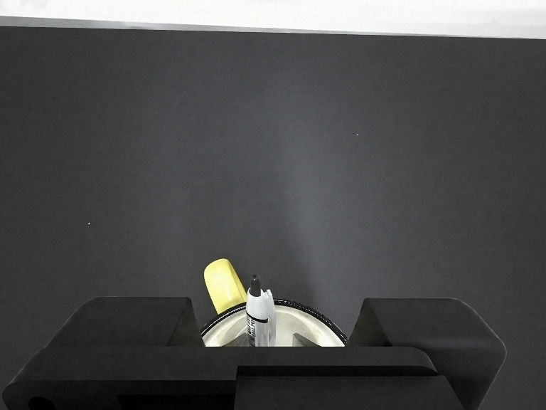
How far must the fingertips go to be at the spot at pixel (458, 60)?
Approximately 34.4 cm.
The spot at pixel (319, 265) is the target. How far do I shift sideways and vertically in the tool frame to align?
Right by 4.2 cm, down by 1.3 cm.
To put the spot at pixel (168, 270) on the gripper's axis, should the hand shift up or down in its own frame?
Down.
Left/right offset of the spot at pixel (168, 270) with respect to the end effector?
Left by 8.4 cm.
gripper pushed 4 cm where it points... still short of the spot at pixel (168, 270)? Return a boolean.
True
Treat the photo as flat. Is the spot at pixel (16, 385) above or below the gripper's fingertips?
Below.
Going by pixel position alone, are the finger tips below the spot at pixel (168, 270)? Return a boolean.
True.
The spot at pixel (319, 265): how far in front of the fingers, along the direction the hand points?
Approximately 8.3 cm.
